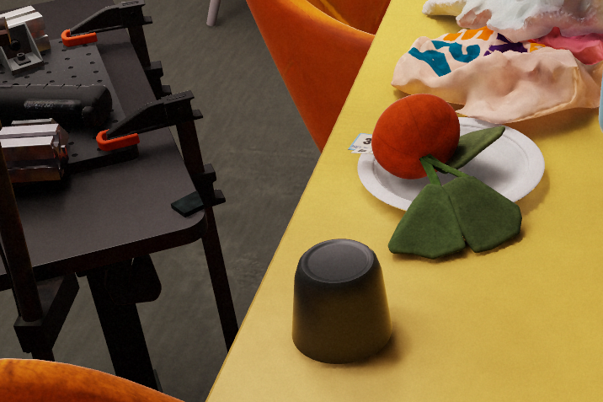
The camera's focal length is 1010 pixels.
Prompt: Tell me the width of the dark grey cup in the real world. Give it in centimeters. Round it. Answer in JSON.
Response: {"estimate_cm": 7}

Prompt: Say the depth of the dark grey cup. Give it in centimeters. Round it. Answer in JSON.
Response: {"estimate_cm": 74}

